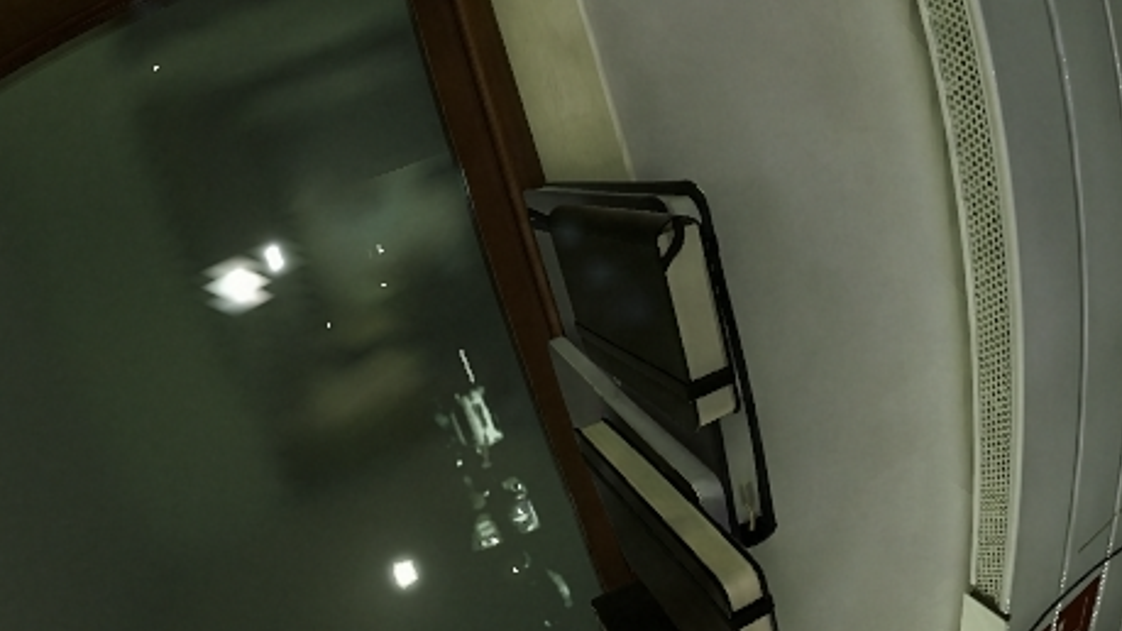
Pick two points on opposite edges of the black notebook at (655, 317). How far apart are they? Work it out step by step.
Actual size ~ 7.7 cm
Opposite edges: (611, 208), (700, 427)
Size in the image = sqrt((700 - 611)**2 + (427 - 208)**2) = 236 px
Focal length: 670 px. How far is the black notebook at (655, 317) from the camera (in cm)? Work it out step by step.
Depth = focal length * actual size / size in the image = 670 * 7.7 / 236 = 21.9 cm
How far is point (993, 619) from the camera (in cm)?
39.3
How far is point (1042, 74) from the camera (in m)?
0.276
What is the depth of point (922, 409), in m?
0.364
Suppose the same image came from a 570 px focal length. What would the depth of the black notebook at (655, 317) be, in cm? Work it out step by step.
Depth = focal length * actual size / size in the image = 570 * 7.7 / 236 = 18.6 cm
